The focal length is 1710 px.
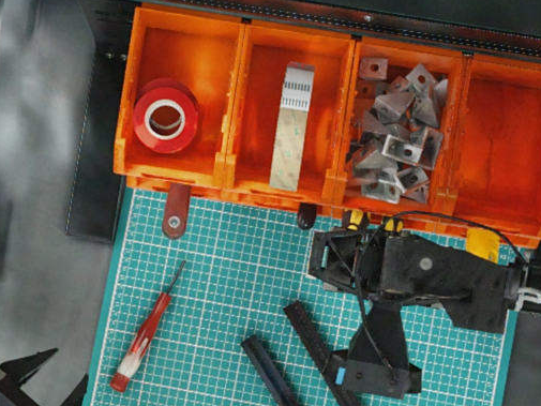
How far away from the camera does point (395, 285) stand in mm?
1461

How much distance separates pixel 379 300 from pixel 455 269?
0.114 metres

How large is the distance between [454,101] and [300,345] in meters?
0.395

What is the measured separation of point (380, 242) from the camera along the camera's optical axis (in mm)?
1593

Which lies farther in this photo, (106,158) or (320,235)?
(106,158)

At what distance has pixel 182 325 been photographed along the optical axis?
6.160 feet

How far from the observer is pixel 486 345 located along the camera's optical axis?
1.879 meters

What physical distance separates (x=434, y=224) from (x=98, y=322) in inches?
15.85

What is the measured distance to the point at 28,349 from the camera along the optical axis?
187.6 cm

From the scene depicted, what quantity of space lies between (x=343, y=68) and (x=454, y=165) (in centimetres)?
15.2

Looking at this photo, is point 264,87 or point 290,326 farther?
point 290,326

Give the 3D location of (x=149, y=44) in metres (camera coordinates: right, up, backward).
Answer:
(-0.119, 0.156, -1.678)

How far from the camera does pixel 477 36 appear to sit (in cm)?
156.2

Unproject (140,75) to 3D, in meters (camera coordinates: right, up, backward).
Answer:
(-0.127, 0.125, -1.677)

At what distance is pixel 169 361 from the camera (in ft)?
6.146

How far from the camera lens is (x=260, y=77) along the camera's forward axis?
5.511 ft
